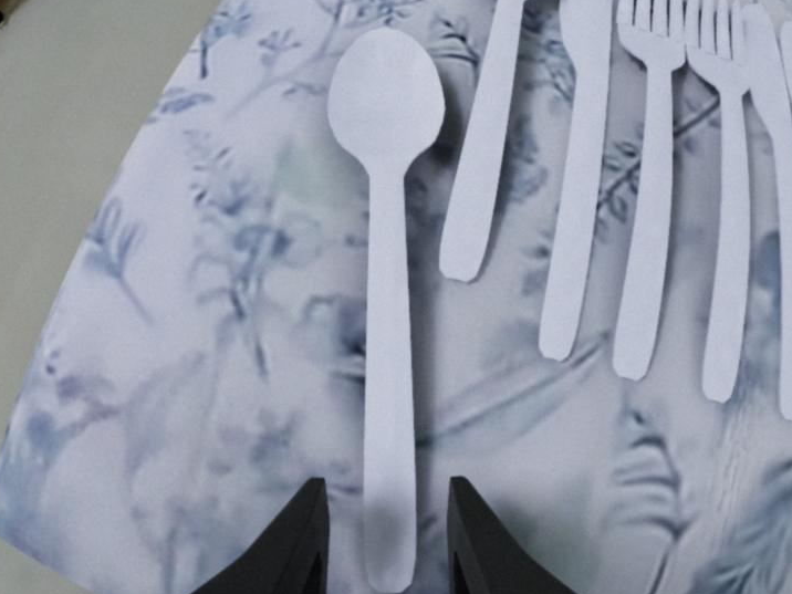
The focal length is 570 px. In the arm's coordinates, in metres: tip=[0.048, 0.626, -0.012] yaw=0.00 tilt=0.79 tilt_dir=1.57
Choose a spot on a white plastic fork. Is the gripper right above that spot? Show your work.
White plastic fork: pixel (727, 308)
Where the gripper would land: (388, 499)
Offset right in the image ~ 0.090 m
Offset up in the image ~ 0.043 m
Image right, in the arm's axes = (cos(yaw), sin(yaw)) = (cos(0.00), sin(0.00)) = (1.000, 0.000)
Image up, in the arm's axes = (-sin(yaw), cos(yaw)) = (0.000, 1.000)
Move = offset right * image right + offset up * image up = 0.090 * (1.000, 0.000) + 0.043 * (0.000, 1.000) = (0.090, 0.043) m
Goal = tip + move = (0.048, 0.626) + (0.090, 0.043) = (0.138, 0.669) m
Length of the move = sqrt(0.090**2 + 0.043**2) = 0.100 m
Lined up (within 0.02 m)? 0.100 >= 0.02, so no
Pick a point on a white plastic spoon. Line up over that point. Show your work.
White plastic spoon: pixel (402, 86)
Where the gripper would land: (388, 499)
Offset right in the image ~ 0.005 m
Offset up in the image ~ 0.114 m
Image right, in the arm's axes = (cos(yaw), sin(yaw)) = (cos(0.00), sin(0.00)) = (1.000, 0.000)
Image up, in the arm's axes = (-sin(yaw), cos(yaw)) = (0.000, 1.000)
Move = offset right * image right + offset up * image up = 0.005 * (1.000, 0.000) + 0.114 * (0.000, 1.000) = (0.005, 0.114) m
Goal = tip + move = (0.048, 0.626) + (0.005, 0.114) = (0.053, 0.740) m
Length of the move = sqrt(0.005**2 + 0.114**2) = 0.114 m
Lined up already (within 0.02 m)? 0.114 >= 0.02, so no
